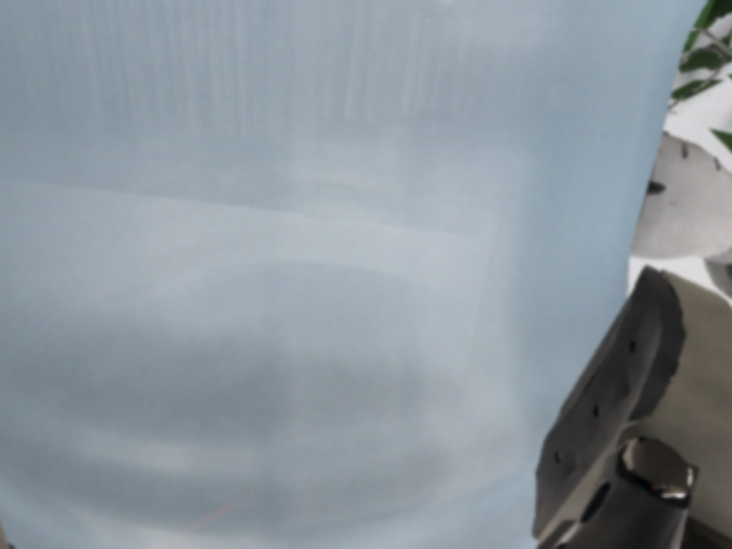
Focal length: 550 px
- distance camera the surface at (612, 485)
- 71 millimetres
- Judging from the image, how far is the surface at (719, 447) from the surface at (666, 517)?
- 16 millimetres
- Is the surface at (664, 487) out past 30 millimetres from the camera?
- yes
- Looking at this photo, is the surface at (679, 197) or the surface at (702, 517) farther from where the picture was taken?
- the surface at (679, 197)
